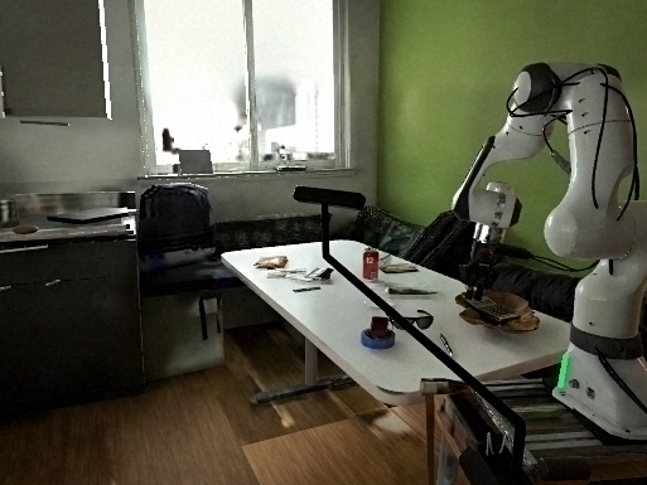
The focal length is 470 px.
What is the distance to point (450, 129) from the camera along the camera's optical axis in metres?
2.724

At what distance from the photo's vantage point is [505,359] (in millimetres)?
1237

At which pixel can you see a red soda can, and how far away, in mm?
[367,265], 1899 mm

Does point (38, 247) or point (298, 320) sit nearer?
point (298, 320)

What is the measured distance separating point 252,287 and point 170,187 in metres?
1.064

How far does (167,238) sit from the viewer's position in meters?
2.650

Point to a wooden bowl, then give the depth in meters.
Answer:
(515, 329), 1.314 meters

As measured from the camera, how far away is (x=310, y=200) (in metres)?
1.031

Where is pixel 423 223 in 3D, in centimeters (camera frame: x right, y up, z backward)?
(64.7, 12.4, -305.2)

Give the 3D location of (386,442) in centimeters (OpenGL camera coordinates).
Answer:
(27.5, -87.1, -207.5)

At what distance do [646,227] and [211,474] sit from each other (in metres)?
1.734

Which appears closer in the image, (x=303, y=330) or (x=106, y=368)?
(x=303, y=330)

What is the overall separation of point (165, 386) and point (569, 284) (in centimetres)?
203.0

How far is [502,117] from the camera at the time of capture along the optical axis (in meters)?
2.361

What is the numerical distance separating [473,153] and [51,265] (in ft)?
7.093

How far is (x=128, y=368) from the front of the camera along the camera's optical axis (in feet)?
7.609

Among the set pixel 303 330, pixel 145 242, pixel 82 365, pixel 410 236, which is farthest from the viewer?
pixel 410 236

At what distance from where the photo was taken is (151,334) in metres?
2.543

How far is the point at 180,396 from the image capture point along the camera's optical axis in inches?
96.02
